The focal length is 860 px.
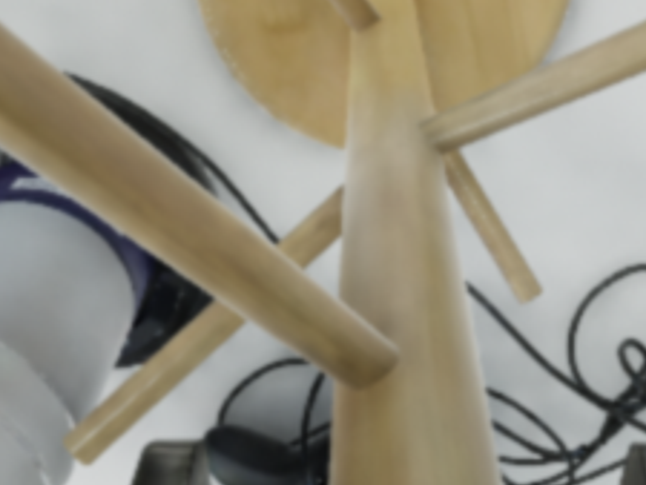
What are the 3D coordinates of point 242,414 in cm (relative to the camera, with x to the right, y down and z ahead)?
(-4.9, 10.6, 51.5)

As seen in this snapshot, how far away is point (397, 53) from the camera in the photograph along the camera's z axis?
9.55 inches

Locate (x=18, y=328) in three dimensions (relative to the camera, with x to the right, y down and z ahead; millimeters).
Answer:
(-108, 32, 311)

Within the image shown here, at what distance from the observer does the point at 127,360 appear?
0.471m

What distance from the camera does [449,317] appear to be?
128 millimetres

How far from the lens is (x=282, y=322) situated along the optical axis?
0.101 m

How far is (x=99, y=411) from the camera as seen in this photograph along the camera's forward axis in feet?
0.635

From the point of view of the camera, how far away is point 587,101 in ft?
1.364

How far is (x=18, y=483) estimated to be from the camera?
0.266 metres

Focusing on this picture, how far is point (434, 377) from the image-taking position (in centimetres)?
11.3

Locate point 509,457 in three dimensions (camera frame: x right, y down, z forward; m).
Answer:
(0.114, 0.132, 0.505)

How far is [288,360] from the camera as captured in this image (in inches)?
19.17

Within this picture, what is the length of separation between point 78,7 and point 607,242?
0.282m

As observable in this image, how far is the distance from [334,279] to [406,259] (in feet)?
1.077
